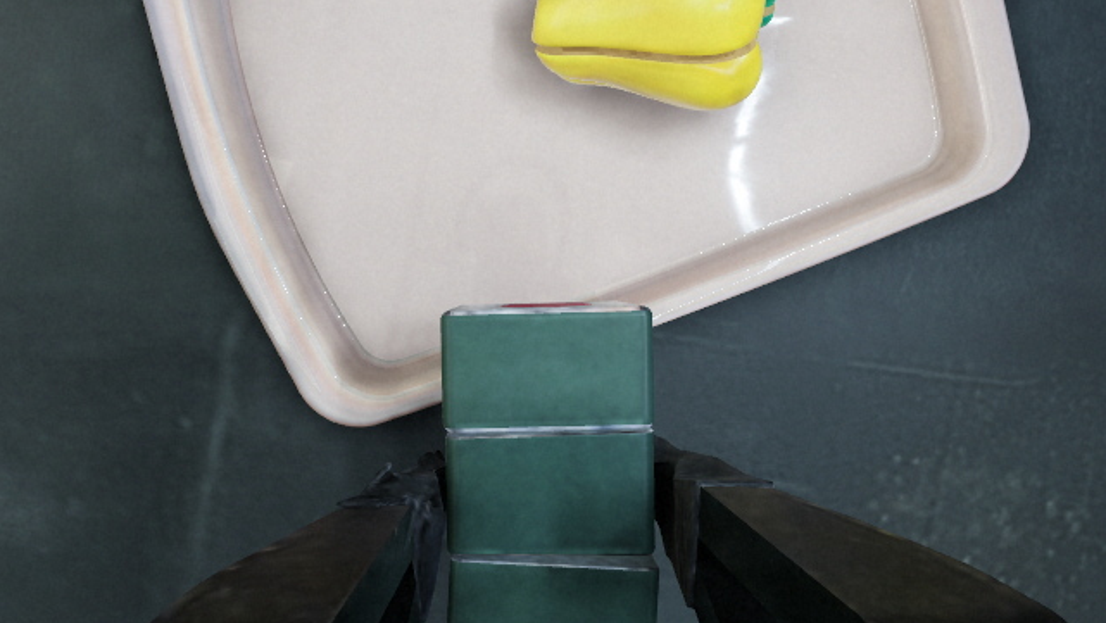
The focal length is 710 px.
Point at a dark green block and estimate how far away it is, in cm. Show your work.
Location: (537, 496)
Edges: (447, 494), (653, 490)
Size in the image = √((653 − 447)² + (494 − 490)²) = 206 px
Actual size ≈ 3.6 cm
Depth = focal length × actual size / size in the image = 710 × 3.6 / 206 = 12.4 cm
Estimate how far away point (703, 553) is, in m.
0.122
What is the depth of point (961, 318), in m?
0.213
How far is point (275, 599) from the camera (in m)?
0.080
